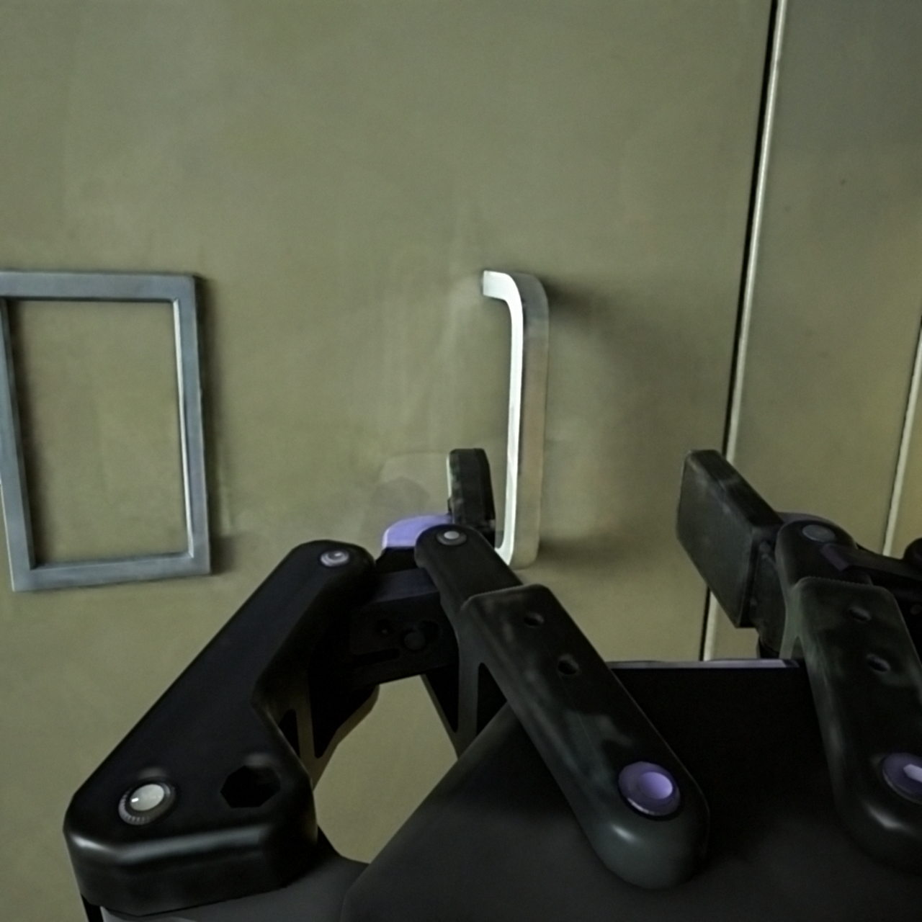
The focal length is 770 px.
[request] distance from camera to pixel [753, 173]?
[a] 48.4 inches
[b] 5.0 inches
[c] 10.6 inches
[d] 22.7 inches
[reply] [c]
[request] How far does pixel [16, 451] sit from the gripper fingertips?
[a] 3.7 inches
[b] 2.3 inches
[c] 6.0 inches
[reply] [c]
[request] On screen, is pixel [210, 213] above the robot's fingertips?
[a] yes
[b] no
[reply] [a]
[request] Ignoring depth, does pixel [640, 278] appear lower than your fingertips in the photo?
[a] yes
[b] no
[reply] [b]
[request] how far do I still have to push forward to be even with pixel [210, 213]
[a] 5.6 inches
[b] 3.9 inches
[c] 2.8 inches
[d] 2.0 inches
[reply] [c]
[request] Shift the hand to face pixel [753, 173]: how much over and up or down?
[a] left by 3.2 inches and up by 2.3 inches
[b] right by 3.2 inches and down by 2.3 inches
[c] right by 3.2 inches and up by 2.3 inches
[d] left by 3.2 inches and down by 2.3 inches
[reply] [c]
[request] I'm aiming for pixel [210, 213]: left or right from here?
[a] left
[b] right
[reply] [a]
